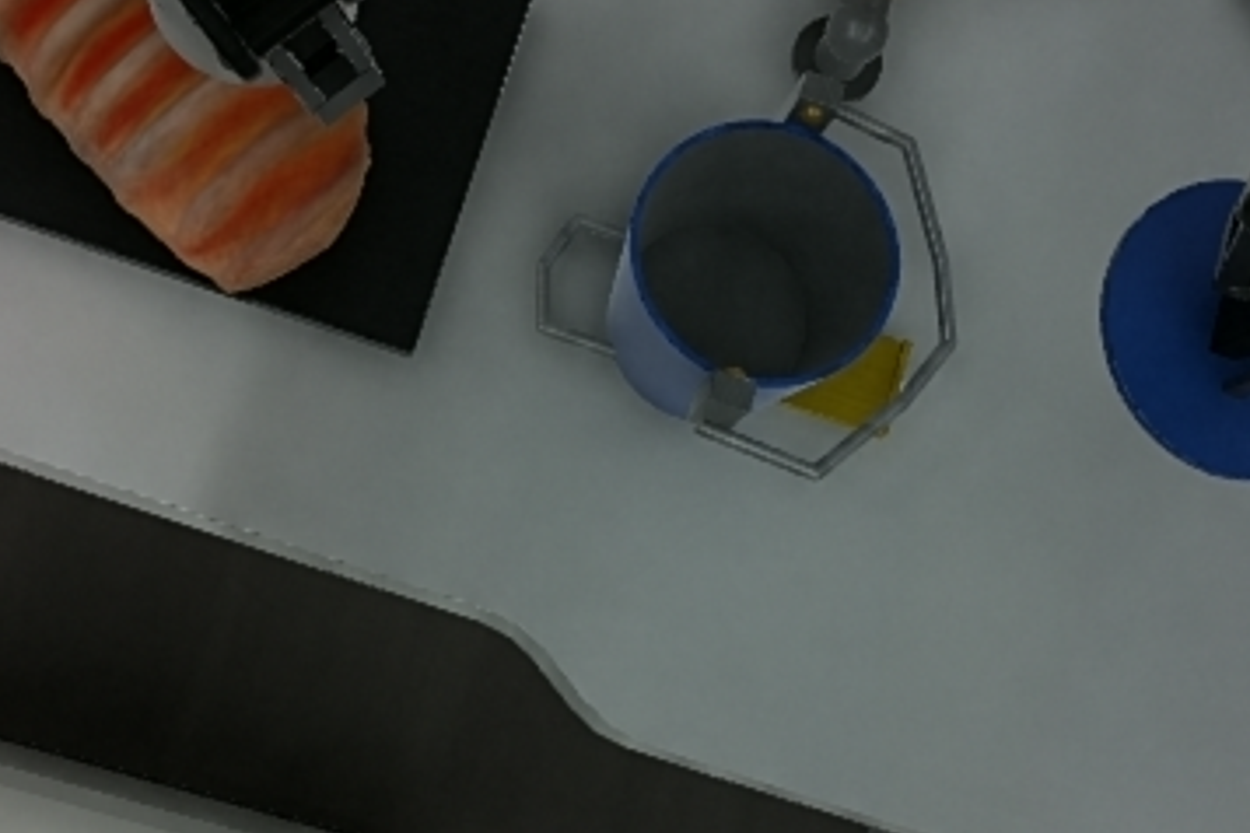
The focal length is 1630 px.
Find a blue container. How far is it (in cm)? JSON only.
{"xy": [744, 257], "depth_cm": 43.9}
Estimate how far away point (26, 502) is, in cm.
114.2
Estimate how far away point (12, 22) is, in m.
0.397
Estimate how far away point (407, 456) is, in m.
0.430
